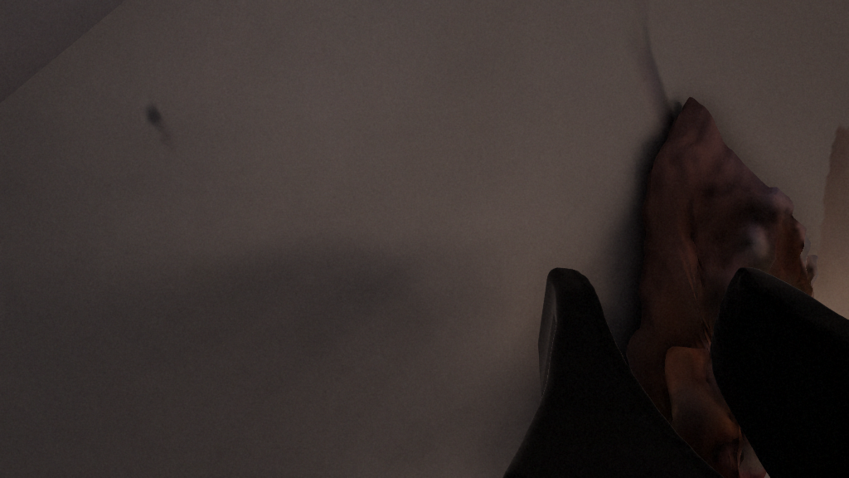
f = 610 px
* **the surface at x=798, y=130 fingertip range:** 11 centimetres
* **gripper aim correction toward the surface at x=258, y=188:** left: 9 centimetres; up: 0 centimetres
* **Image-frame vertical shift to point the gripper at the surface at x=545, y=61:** up
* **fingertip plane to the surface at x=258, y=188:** 6 centimetres
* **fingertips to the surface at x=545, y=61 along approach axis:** 9 centimetres
